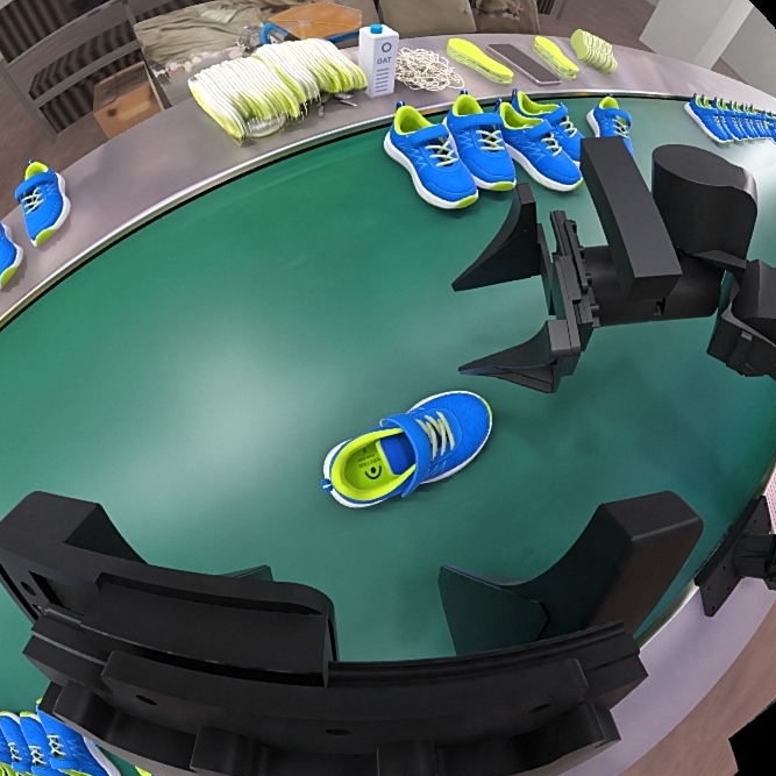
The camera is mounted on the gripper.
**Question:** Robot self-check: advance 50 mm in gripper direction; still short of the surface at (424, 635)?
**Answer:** yes

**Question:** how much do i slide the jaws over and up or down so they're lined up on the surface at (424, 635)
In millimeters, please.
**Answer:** right: 66 mm / down: 223 mm

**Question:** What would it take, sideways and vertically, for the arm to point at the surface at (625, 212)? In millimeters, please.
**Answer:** right: 126 mm / up: 157 mm

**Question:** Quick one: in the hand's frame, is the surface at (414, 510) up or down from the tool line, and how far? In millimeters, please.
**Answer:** down: 110 mm

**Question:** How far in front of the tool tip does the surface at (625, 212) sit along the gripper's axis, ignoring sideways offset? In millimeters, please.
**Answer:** 43 mm

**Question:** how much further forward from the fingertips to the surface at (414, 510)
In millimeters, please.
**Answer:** 173 mm

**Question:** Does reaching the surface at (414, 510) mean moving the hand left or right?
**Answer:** right

